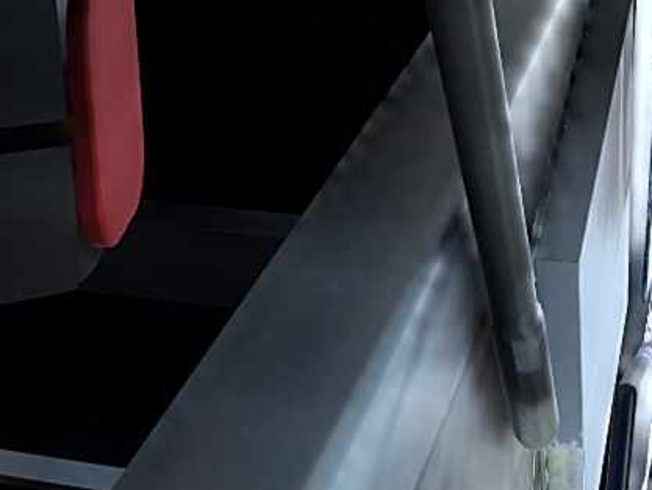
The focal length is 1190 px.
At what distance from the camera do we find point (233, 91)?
779 mm

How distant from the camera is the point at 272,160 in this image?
79.6 cm

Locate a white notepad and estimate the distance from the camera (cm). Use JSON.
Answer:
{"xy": [594, 265], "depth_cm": 28.5}

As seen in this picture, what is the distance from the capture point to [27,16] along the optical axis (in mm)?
129

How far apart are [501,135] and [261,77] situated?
1.984 ft

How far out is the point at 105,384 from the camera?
953mm

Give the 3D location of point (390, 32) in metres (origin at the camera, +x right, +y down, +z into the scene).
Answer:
(0.039, -0.130, 0.722)

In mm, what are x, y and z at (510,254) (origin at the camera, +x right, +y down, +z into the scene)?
(31, 2, 197)

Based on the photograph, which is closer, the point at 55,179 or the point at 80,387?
the point at 55,179

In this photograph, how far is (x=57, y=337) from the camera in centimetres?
94.4

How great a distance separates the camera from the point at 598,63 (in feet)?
0.98

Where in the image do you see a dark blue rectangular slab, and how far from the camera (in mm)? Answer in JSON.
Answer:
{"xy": [635, 390], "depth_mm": 442}

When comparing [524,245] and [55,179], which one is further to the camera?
[524,245]

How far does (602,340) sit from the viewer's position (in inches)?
12.80

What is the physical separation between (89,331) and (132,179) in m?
0.79

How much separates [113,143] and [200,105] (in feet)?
2.14

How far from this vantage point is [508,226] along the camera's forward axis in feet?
0.63

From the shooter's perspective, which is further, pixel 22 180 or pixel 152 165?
pixel 152 165

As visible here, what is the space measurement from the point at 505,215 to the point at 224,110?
614mm
